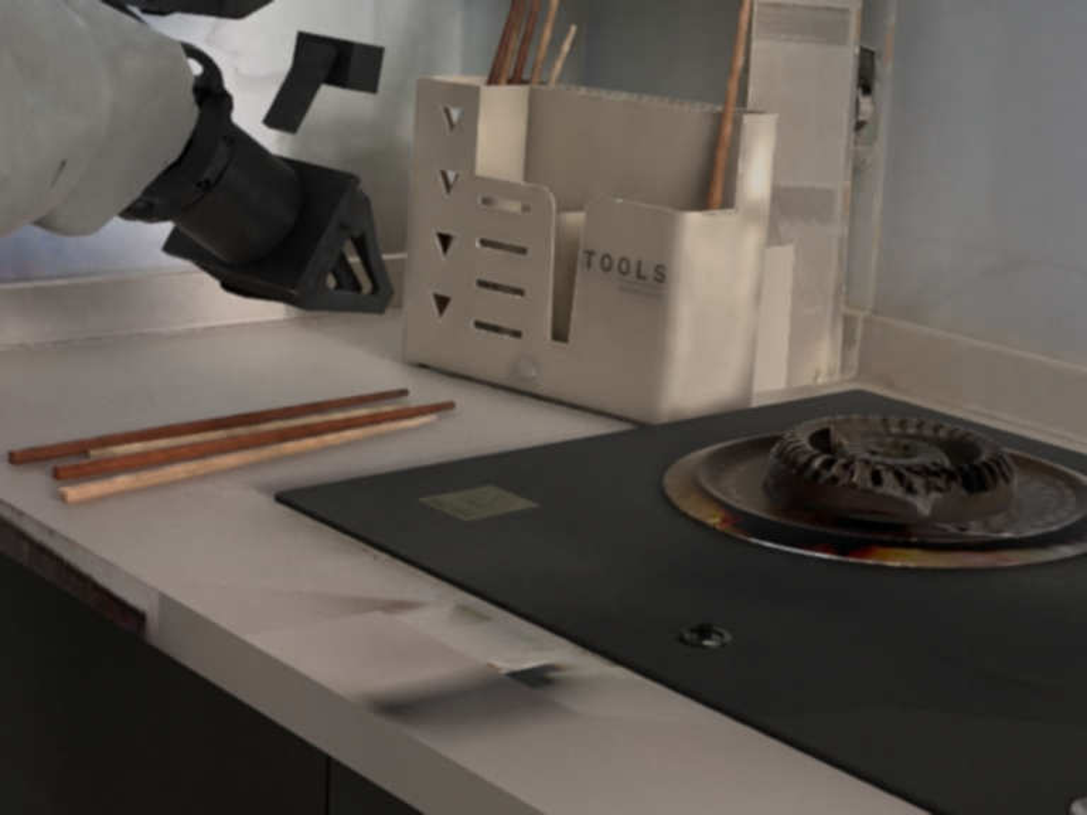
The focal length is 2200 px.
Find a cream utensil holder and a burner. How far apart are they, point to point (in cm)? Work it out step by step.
Cream utensil holder: at (589, 194), depth ≈ 130.1 cm
Burner: at (917, 457), depth ≈ 107.8 cm
Difference in the image plane ≈ 21.7 cm
Depth difference = 130.1 − 107.8 = 22.3 cm
Total distance = √(difference in the image plane² + depth difference²) = √(21.7² + 22.3²) = 31.1 cm
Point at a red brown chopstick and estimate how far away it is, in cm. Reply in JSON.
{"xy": [425, 409], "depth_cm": 124.2}
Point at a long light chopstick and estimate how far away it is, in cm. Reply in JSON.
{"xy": [145, 478], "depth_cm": 107.5}
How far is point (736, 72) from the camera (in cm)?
121.7
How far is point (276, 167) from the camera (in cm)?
107.3
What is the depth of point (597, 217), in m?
1.24
